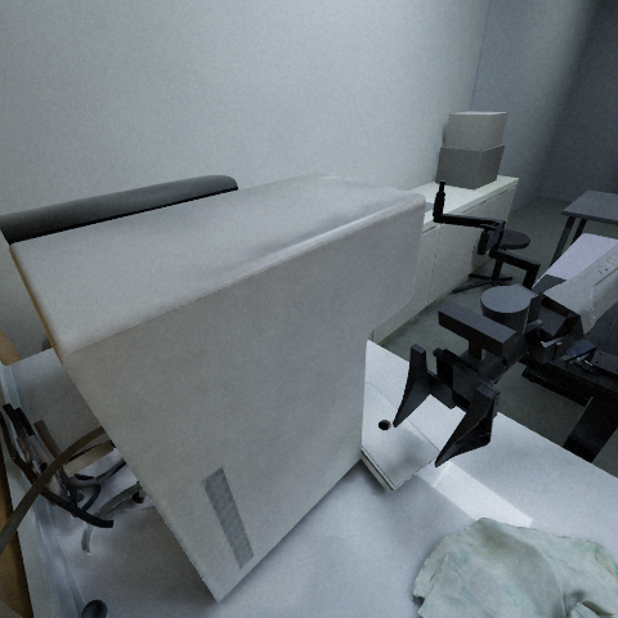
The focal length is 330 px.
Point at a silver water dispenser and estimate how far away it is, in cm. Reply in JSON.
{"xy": [143, 304], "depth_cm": 18.0}
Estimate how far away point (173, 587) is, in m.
0.381
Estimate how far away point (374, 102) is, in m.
1.768
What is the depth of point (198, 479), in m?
0.256
